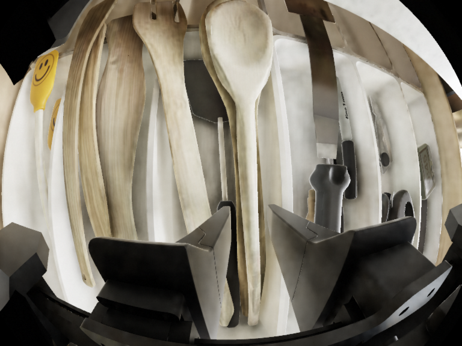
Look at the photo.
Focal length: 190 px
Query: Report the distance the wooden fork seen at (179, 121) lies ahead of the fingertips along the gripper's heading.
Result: 0.022 meters.
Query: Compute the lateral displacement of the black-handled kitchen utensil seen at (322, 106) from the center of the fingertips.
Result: Right by 0.071 meters.
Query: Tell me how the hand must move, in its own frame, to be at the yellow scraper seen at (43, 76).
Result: Left by 0.201 meters, up by 0.120 meters, forward by 0.025 meters.
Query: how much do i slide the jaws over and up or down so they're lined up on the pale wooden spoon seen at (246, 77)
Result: Left by 0.001 meters, up by 0.084 meters.
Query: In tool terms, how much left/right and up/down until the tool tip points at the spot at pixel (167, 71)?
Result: Left by 0.056 meters, up by 0.091 meters.
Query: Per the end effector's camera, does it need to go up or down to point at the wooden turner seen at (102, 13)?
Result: Up.
